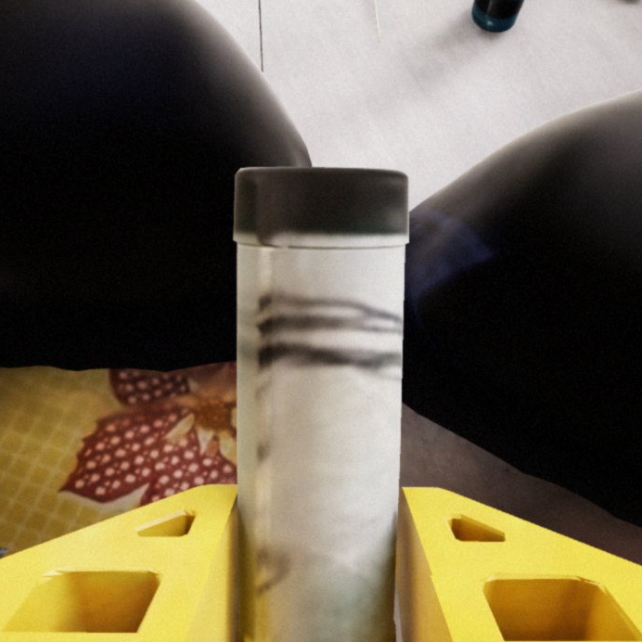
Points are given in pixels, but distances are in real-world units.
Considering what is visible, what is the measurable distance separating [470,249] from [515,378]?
3.0 cm

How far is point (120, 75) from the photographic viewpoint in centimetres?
15.1

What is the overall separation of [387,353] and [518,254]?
0.073m

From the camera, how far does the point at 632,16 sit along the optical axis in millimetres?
259

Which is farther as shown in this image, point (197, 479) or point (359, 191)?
point (197, 479)

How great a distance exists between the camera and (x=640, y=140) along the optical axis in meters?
0.156

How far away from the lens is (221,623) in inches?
3.23

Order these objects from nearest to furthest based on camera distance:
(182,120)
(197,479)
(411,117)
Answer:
1. (182,120)
2. (197,479)
3. (411,117)

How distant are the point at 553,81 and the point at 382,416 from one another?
198 millimetres

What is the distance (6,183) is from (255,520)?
102 mm

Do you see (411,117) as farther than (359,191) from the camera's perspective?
Yes

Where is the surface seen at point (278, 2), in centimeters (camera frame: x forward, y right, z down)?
(25.6, -1.4, -10.3)

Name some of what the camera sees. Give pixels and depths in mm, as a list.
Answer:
- whitish cylinder (326, 288): 78 mm

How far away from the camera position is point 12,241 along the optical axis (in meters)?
0.167

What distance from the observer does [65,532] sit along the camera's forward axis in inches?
7.58

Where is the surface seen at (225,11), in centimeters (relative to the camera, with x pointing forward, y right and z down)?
(25.4, -3.0, -9.9)

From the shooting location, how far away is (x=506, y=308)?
0.153 metres

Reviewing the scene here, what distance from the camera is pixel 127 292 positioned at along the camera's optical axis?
17.9 centimetres
